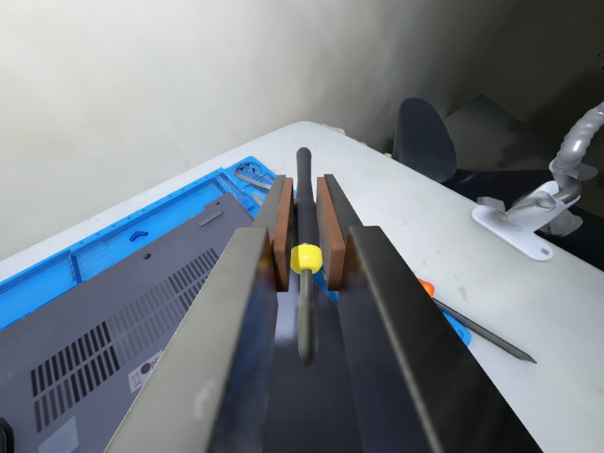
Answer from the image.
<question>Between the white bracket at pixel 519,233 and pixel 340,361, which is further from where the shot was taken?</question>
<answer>The white bracket at pixel 519,233 sits farther back.</answer>
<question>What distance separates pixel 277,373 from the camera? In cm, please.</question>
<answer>Somewhere near 12 cm.</answer>
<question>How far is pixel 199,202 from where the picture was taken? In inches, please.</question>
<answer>It's roughly 9 in from the lens.</answer>
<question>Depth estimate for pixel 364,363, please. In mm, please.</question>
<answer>I'd say 29 mm.</answer>
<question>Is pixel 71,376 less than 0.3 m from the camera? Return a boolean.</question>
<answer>true</answer>
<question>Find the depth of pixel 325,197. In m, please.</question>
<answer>Roughly 0.06 m.</answer>
